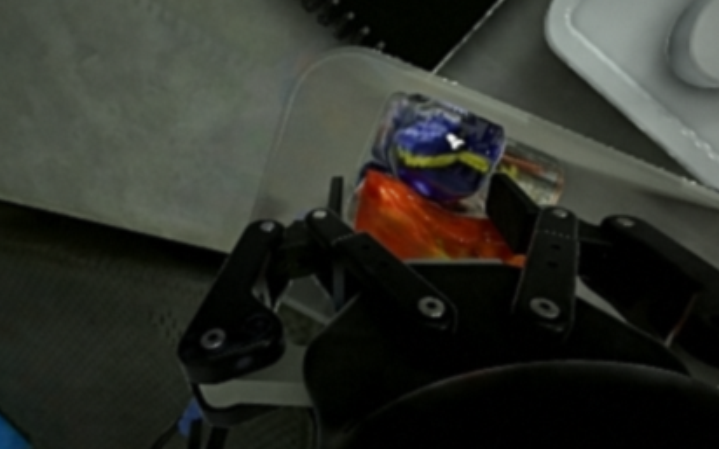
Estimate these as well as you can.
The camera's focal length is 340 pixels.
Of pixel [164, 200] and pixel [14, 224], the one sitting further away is pixel [14, 224].
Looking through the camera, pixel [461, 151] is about 14.5 cm away.
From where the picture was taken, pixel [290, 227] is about 12.5 cm away.
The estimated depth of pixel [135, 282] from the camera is 46.3 cm.
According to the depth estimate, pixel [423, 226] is 17.0 cm from the camera.
